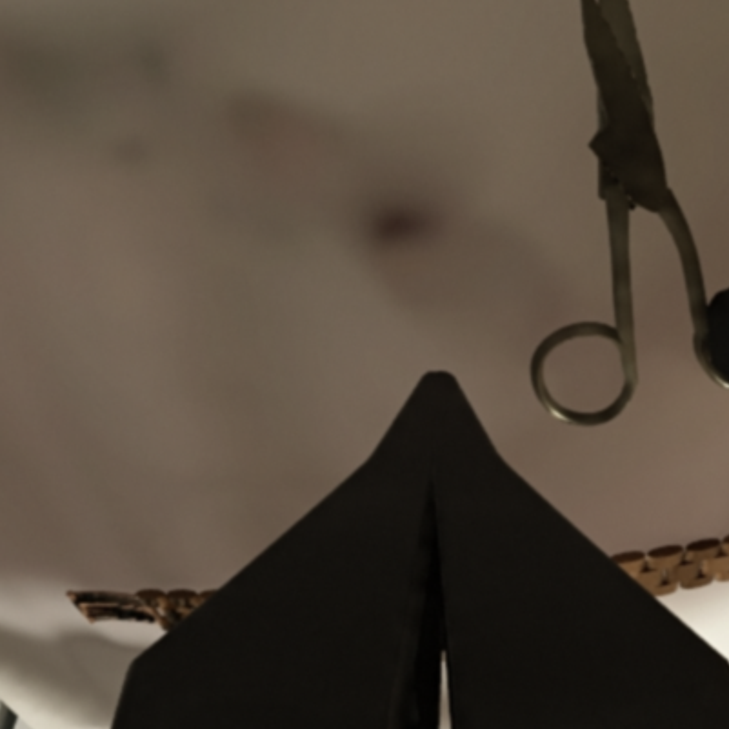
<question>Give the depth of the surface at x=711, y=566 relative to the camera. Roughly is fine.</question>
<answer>15 cm</answer>
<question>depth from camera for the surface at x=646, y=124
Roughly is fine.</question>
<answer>9 cm</answer>
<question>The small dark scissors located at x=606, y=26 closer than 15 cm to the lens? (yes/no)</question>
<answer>Yes</answer>
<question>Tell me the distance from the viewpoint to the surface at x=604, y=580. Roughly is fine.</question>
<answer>5 cm</answer>
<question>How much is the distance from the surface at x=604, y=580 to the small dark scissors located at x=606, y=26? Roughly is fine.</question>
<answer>7 cm</answer>
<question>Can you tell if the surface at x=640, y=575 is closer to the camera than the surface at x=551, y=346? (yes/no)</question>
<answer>No</answer>
